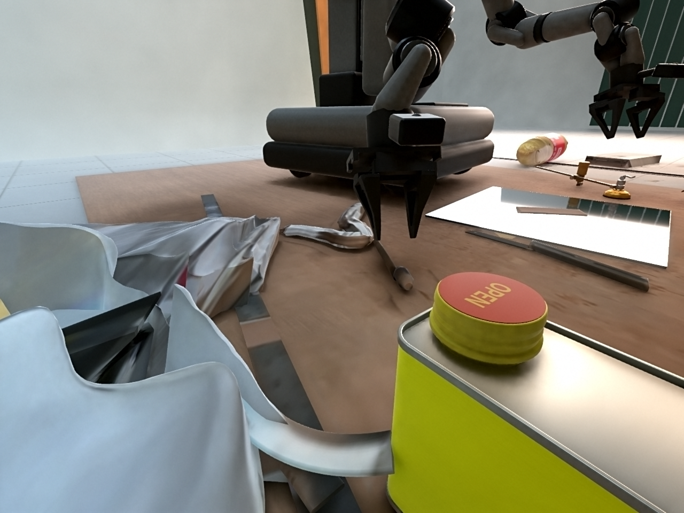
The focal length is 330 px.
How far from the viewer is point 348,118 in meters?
0.708

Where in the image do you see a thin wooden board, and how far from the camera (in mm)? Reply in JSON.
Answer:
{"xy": [557, 211], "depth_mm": 632}

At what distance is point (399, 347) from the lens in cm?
13.4

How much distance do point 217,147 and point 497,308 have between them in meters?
2.117

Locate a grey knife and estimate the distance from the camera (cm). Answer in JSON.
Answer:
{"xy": [596, 266], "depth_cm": 40.5}

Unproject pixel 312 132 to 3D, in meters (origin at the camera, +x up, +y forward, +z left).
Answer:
(0.294, 0.783, 0.069)

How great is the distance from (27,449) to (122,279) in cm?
22.9

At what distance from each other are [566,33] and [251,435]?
1.037 m

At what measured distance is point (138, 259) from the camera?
304 mm

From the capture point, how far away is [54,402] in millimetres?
124

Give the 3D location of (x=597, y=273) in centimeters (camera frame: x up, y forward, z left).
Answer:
(-2.1, 40.3, -31.2)

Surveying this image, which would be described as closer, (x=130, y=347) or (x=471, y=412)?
(x=471, y=412)

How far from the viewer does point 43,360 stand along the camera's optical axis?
0.126m

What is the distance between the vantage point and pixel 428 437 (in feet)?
0.430

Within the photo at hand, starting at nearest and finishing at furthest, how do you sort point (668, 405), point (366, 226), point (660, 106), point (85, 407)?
1. point (668, 405)
2. point (85, 407)
3. point (366, 226)
4. point (660, 106)

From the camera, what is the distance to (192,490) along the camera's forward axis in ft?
0.427

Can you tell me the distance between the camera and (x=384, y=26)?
2.450 feet

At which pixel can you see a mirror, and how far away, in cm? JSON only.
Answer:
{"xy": [630, 230], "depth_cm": 53.9}

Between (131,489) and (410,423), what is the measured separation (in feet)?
0.352

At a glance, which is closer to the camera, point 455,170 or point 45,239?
point 45,239
